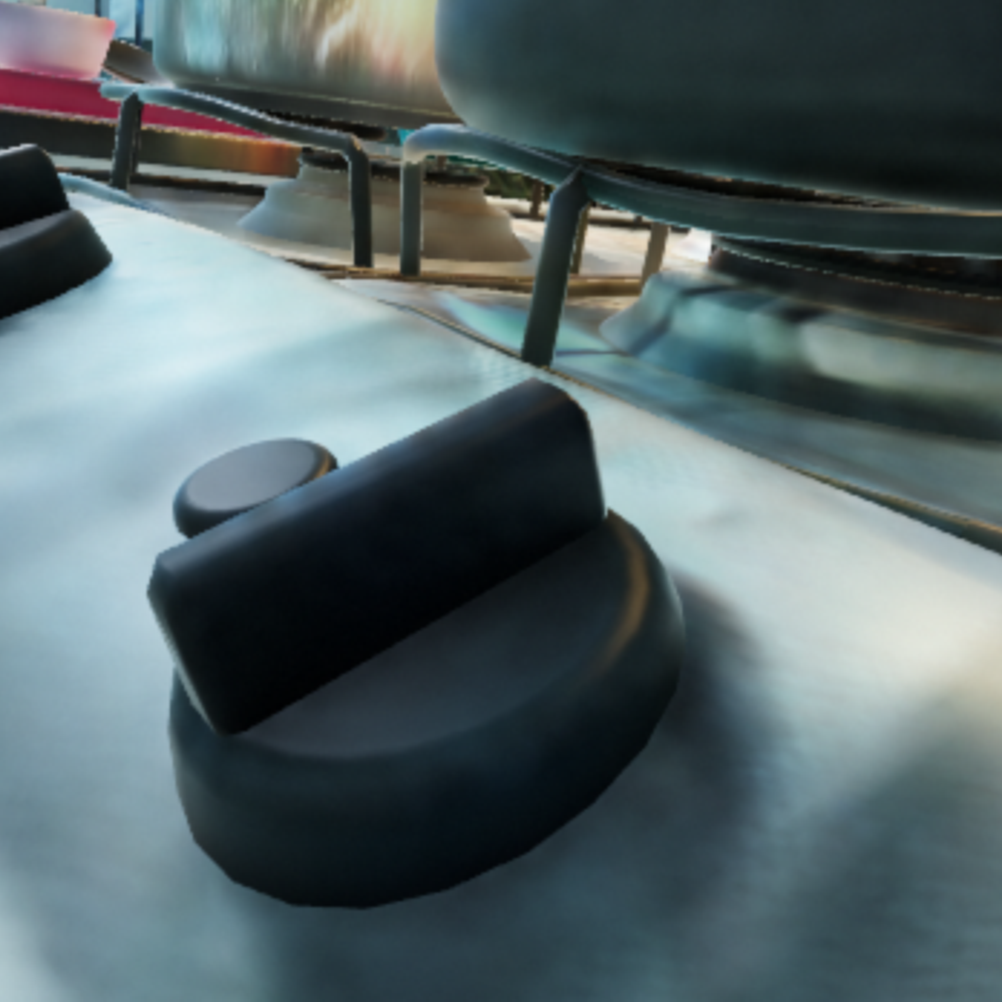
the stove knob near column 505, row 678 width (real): 4.3 centimetres
